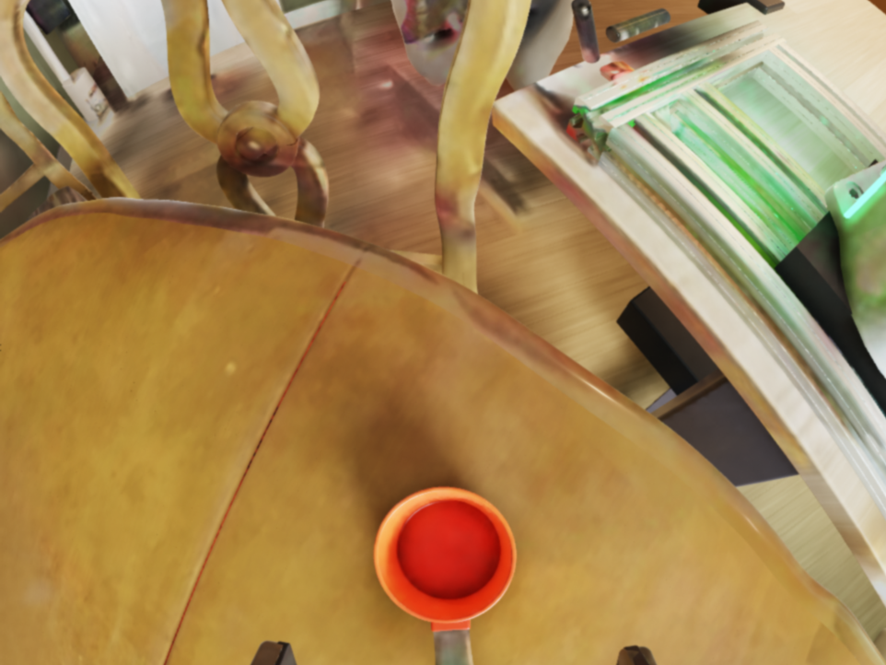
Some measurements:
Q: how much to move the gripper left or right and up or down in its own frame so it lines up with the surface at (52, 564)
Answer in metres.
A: left 0.242 metres, down 0.075 metres
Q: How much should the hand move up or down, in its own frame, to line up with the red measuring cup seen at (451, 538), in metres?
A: down 0.031 metres
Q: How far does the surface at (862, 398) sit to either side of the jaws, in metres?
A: right 0.229 metres
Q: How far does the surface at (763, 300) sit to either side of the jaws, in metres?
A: right 0.174 metres
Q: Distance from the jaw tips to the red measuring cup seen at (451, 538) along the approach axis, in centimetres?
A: 9.5 centimetres
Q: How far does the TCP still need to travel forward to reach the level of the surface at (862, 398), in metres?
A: 0.116 metres
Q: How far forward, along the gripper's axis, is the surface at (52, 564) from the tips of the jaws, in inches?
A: 2.7 inches
